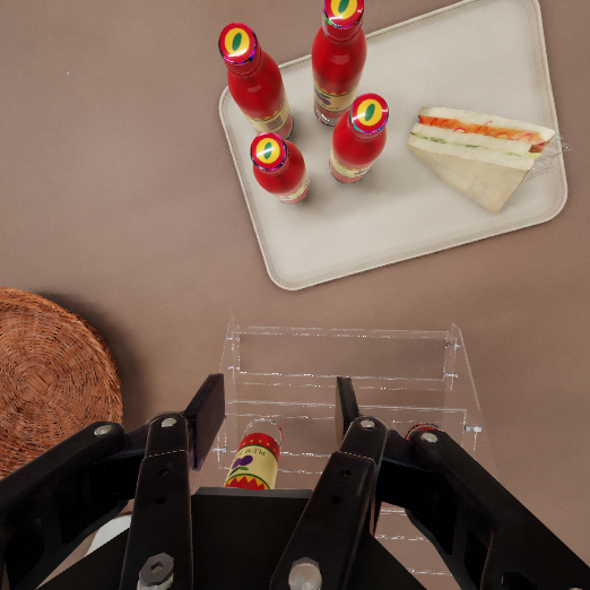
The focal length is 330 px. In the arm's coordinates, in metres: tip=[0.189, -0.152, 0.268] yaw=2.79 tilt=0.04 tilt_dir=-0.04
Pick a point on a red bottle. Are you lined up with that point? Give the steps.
Red bottle: at (268, 435)
Going straight down, the gripper lands at: (306, 286)
Gap right in the image ~ -0.036 m
Gap up in the image ~ -0.153 m
Image right, in the arm's axes = (cos(yaw), sin(yaw)) = (cos(2.79), sin(2.79)) = (-0.939, 0.344)
Image up, in the arm's axes = (-sin(yaw), cos(yaw)) = (-0.344, -0.939)
Move = gap right * image right + gap up * image up = -0.036 * (-0.939, 0.344) + (-0.153) * (-0.344, -0.939) = (0.086, 0.131) m
Goal = tip + move = (0.189, -0.152) + (0.086, 0.131) = (0.275, -0.021) m
Length of the move = sqrt(0.086**2 + 0.131**2) = 0.157 m
Lined up (within 0.02 m)? 0.157 >= 0.02, so no
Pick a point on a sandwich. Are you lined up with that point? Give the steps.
Sandwich: at (456, 155)
Going straight down, the gripper lands at: (306, 286)
Gap right in the image ~ 0.159 m
Gap up in the image ~ 0.155 m
Image right, in the arm's axes = (cos(yaw), sin(yaw)) = (cos(2.79), sin(2.79)) = (-0.939, 0.344)
Image up, in the arm's axes = (-sin(yaw), cos(yaw)) = (-0.344, -0.939)
Move = gap right * image right + gap up * image up = 0.159 * (-0.939, 0.344) + 0.155 * (-0.344, -0.939) = (-0.203, -0.091) m
Goal = tip + move = (0.189, -0.152) + (-0.203, -0.091) = (-0.014, -0.243) m
Length of the move = sqrt((-0.203)**2 + (-0.091)**2) = 0.222 m
Lined up (within 0.02 m)? 0.222 >= 0.02, so no
